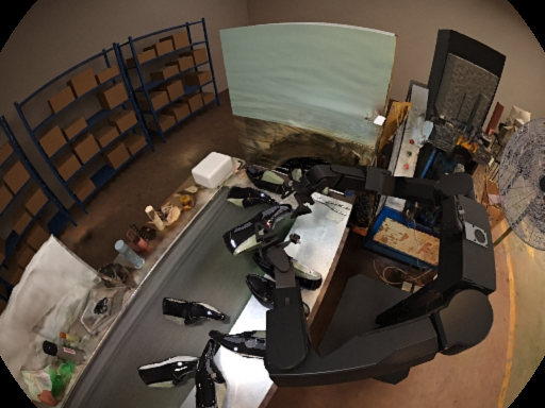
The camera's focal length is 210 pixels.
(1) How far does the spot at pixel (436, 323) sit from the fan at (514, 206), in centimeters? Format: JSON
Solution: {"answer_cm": 131.3}
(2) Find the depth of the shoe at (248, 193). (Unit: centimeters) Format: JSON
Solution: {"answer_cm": 102.3}
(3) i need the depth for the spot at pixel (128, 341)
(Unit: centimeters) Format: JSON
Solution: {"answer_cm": 63.1}
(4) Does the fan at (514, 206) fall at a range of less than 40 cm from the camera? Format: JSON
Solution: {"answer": false}
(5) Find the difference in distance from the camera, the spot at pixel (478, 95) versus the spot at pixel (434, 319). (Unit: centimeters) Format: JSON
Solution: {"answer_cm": 30.6}
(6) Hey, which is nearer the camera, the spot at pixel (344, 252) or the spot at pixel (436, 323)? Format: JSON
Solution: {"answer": "spot at pixel (436, 323)"}
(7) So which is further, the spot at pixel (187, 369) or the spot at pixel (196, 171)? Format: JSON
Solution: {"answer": "spot at pixel (196, 171)"}
